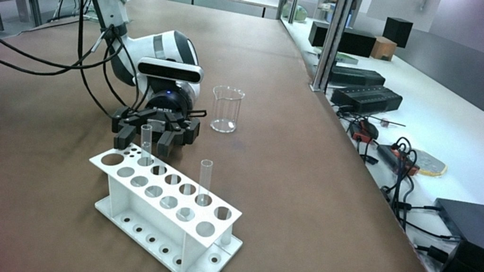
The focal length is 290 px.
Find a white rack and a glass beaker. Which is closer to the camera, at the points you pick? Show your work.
White rack: pixel (193, 233), depth ≈ 33.5 cm
Glass beaker: pixel (221, 108), depth ≈ 69.3 cm
Comparison: 33.5 < 69.3
Closer to the camera: white rack
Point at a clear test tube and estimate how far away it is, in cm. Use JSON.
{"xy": [147, 156], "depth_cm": 42.3}
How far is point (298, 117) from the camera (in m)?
0.881
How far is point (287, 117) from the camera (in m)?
0.868
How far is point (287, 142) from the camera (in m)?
0.741
